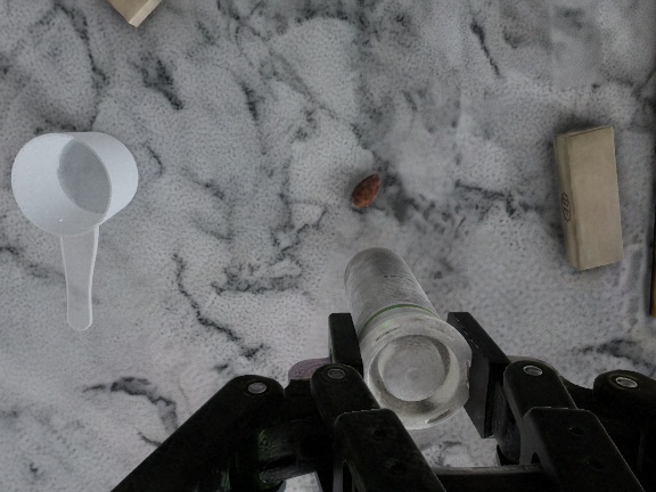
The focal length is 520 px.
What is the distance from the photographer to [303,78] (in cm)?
27.4

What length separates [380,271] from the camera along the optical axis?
7.47 inches

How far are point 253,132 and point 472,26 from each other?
0.13 metres

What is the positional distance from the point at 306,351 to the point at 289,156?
117 millimetres

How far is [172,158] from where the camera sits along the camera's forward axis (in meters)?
0.28

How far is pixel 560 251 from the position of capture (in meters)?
0.31

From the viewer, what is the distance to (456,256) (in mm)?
306

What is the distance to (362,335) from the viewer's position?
15.6 centimetres

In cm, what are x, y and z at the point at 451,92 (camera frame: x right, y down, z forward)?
(6.6, -8.2, 28.2)

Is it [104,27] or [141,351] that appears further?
[141,351]

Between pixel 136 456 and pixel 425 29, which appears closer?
pixel 425 29

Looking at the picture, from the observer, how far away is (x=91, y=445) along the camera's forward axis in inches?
12.67

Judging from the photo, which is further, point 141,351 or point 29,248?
point 141,351

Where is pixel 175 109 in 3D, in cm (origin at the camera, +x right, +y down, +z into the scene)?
(-8.1, -7.3, 27.3)

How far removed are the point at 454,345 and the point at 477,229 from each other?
0.563 ft

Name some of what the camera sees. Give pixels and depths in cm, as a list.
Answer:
- wooden block (588, 244): 29.3 cm
- cup (79, 208): 27.9 cm
- almond (368, 190): 28.4 cm

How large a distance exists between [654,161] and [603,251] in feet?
0.19

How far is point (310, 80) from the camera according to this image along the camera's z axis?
0.28 meters
